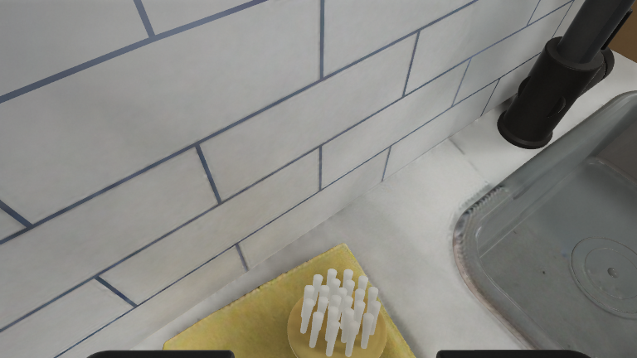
Operator: Give the depth of the spot at (493, 187) relative to the camera. [metres]
Robot: 0.245
Operator: I'm wondering how far the yellow brush at (337, 322) is from the spot at (493, 187). [metres]
Robot: 0.157
Operator: Which of the spot at (167, 173) and the spot at (624, 149) is at the greater distance from the camera?
Robot: spot at (624, 149)
Operator: Checking: how far is the spot at (372, 272) from the spot at (624, 149) (metres)?
Robot: 0.263
Operator: Find how much deeper the spot at (461, 128) is than the yellow brush at (337, 322) in this image. [metres]
Robot: 0.134
